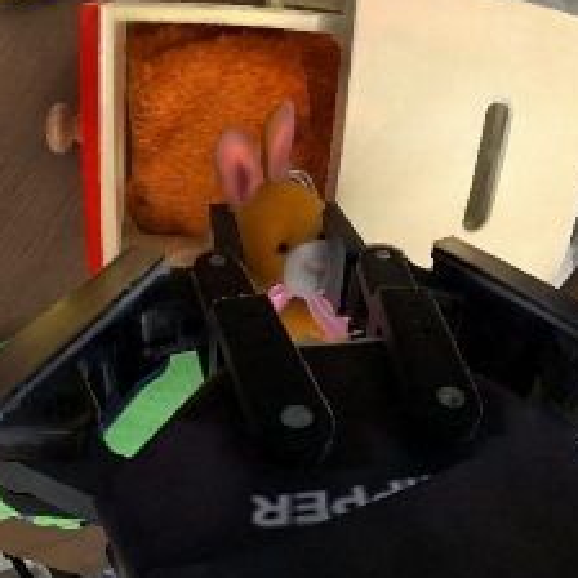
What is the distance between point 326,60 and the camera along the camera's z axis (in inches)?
8.83

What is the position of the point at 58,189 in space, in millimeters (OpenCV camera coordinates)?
(-127, -54, 265)

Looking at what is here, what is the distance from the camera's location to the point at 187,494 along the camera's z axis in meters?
0.07

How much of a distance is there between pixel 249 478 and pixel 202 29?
0.18m

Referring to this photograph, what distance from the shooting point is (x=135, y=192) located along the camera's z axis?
22.3 centimetres

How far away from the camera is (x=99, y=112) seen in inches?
6.68

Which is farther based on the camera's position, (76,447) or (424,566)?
(76,447)

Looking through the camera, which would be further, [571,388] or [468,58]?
[468,58]

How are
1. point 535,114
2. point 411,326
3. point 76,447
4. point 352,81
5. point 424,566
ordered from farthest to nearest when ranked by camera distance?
1. point 535,114
2. point 352,81
3. point 411,326
4. point 76,447
5. point 424,566

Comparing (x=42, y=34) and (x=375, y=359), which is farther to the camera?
(x=42, y=34)

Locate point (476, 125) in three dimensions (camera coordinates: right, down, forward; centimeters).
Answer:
(8.0, -6.4, 20.2)

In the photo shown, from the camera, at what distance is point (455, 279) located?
0.411 feet

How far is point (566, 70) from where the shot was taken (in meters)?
0.20

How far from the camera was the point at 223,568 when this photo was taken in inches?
1.80

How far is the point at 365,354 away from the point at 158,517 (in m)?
0.05

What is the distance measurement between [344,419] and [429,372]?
0.02 meters

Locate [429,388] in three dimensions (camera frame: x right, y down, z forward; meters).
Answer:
(0.023, 0.016, 0.083)

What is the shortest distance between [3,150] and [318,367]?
231 millimetres

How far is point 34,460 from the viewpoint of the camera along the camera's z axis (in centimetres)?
7.6

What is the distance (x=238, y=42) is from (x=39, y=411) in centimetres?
17.2

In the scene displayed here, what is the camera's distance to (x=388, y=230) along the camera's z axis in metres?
0.21

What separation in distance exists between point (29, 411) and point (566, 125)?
245mm

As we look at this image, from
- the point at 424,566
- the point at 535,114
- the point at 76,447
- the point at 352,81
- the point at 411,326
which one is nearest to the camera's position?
the point at 424,566
